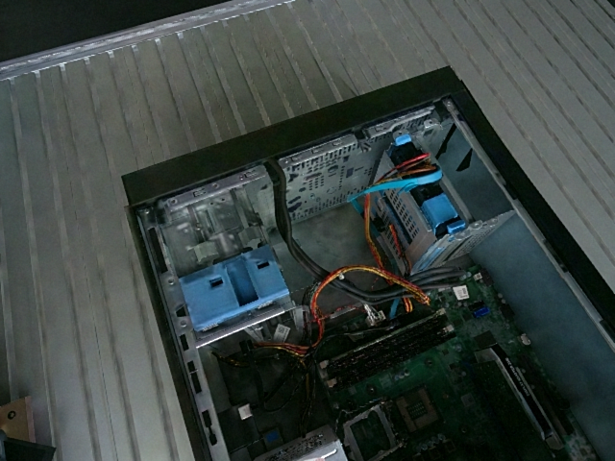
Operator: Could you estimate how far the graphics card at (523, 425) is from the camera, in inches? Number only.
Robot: 15.0
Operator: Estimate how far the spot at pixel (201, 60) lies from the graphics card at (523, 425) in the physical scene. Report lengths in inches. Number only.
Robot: 26.1
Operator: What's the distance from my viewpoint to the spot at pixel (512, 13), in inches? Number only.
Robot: 27.4
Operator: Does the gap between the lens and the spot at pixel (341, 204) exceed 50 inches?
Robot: Nope.
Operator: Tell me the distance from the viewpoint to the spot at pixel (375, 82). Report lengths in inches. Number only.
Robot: 24.9
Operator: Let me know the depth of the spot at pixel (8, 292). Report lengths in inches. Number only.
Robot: 20.3
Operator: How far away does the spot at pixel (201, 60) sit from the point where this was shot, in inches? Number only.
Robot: 25.6
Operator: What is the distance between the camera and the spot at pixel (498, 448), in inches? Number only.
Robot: 16.6
